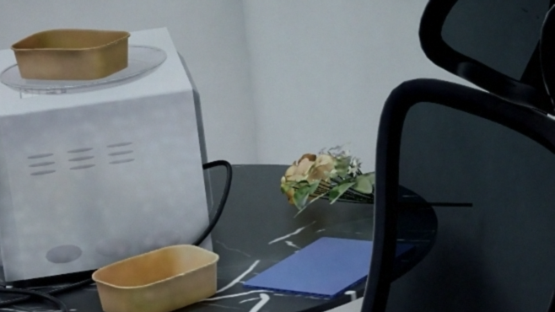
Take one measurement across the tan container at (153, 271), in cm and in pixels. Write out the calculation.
Actual size ≈ 16.4 cm
Edge pixels: (100, 300), (216, 264)
Size in pixels = √((216 - 100)² + (300 - 264)²) = 121 px
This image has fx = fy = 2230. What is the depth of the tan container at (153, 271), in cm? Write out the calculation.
Distance from the camera = focal length · actual size / size in pixels = 2230 · 16.4 / 121 = 302.2 cm
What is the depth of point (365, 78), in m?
3.768
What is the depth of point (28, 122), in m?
3.066
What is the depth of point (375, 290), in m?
2.889
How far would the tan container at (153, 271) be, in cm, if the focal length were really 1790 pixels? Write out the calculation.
Distance from the camera = focal length · actual size / size in pixels = 1790 · 16.4 / 121 = 242.6 cm
